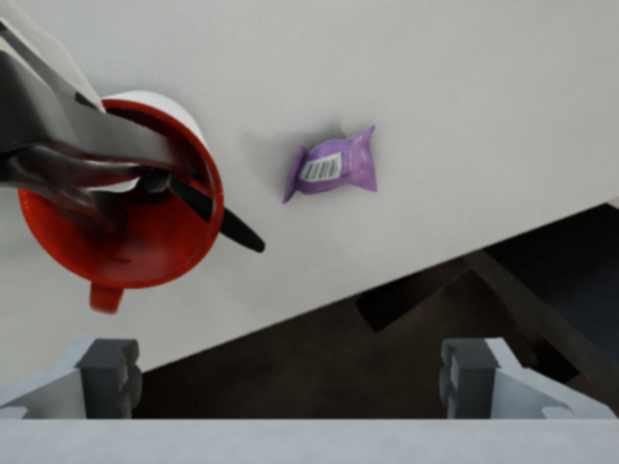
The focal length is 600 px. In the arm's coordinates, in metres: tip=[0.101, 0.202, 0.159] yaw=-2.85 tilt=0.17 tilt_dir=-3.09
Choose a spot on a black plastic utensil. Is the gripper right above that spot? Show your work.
Black plastic utensil: pixel (202, 202)
Spot straight below the gripper: (240, 153)
Offset right in the picture ≈ -0.024 m
Offset up in the picture ≈ -0.004 m
Picture right, in the arm's axes = (cos(yaw), sin(yaw)) = (cos(-2.85), sin(-2.85)) = (-0.958, -0.287)
Picture up, in the arm's axes = (-sin(yaw), cos(yaw)) = (0.287, -0.958)
Move = offset right × picture right + offset up × picture up = -0.024 × (-0.958, -0.287) + (-0.004) × (0.287, -0.958) = (0.022, 0.011) m
New position = tip + move = (0.101, 0.202) + (0.022, 0.011) = (0.123, 0.213) m
Length of the move = √(0.022² + 0.011²) = 0.025 m
Lined up (within 0.02 m)? 0.025 ≥ 0.02, so no
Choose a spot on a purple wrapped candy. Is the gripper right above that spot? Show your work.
Purple wrapped candy: pixel (323, 163)
Spot straight below the gripper: (240, 153)
Offset right in the picture ≈ 0.051 m
Offset up in the picture ≈ -0.004 m
Picture right, in the arm's axes = (cos(yaw), sin(yaw)) = (cos(-2.85), sin(-2.85)) = (-0.958, -0.287)
Picture up, in the arm's axes = (-sin(yaw), cos(yaw)) = (0.287, -0.958)
Move = offset right × picture right + offset up × picture up = 0.051 × (-0.958, -0.287) + (-0.004) × (0.287, -0.958) = (-0.050, -0.011) m
New position = tip + move = (0.101, 0.202) + (-0.050, -0.011) = (0.051, 0.191) m
Length of the move = √((-0.050)² + (-0.011)²) = 0.051 m
Lined up (within 0.02 m)? 0.051 ≥ 0.02, so no
